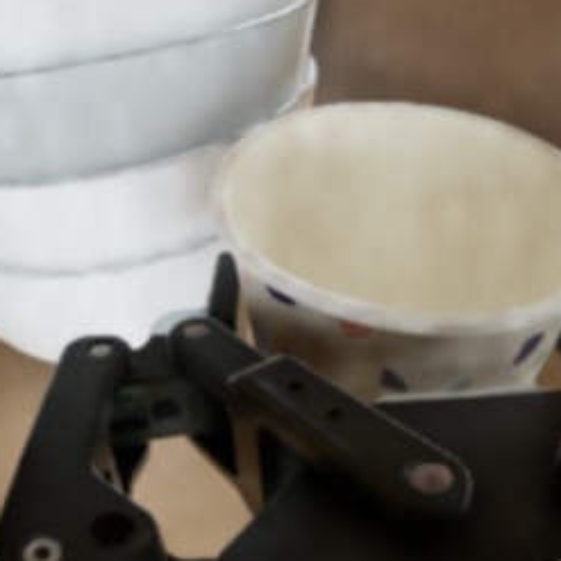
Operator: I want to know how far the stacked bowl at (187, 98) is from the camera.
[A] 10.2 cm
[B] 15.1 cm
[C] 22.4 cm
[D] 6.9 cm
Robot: [B]
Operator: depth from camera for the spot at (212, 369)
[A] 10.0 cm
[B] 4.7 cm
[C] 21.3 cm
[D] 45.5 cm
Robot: [A]
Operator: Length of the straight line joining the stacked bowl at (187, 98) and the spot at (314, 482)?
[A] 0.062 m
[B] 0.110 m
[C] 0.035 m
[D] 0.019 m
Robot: [B]
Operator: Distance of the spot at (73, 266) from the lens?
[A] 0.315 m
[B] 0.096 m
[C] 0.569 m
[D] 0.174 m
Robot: [D]
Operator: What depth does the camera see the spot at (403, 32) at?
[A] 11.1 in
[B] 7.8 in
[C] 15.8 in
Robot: [B]
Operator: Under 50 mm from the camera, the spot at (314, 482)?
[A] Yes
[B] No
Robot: [B]
